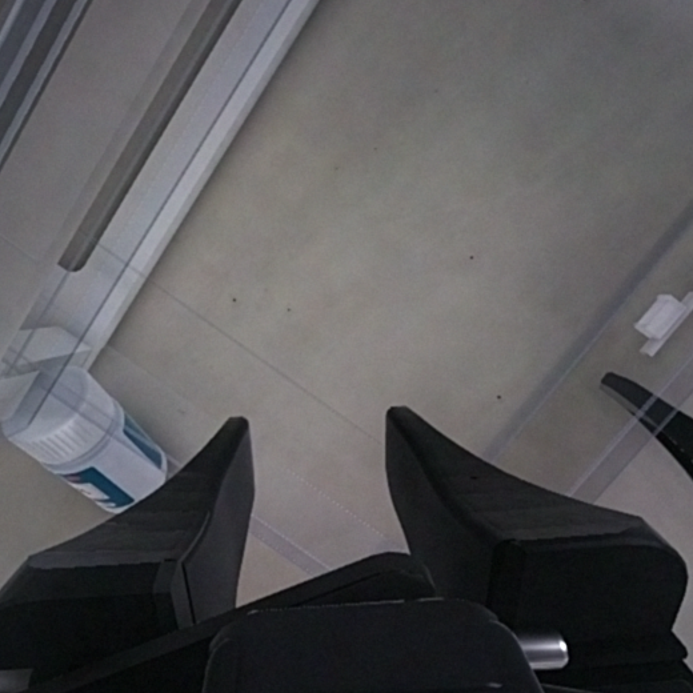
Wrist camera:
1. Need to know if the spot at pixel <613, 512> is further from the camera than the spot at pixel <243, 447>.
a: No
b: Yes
a
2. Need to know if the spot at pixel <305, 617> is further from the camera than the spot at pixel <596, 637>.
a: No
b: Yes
a
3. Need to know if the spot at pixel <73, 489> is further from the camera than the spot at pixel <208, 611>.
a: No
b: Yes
b
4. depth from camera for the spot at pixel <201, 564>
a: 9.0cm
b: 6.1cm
b
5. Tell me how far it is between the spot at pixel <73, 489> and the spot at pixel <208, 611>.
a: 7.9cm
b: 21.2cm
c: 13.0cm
b
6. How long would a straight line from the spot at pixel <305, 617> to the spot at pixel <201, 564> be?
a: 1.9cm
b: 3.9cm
b
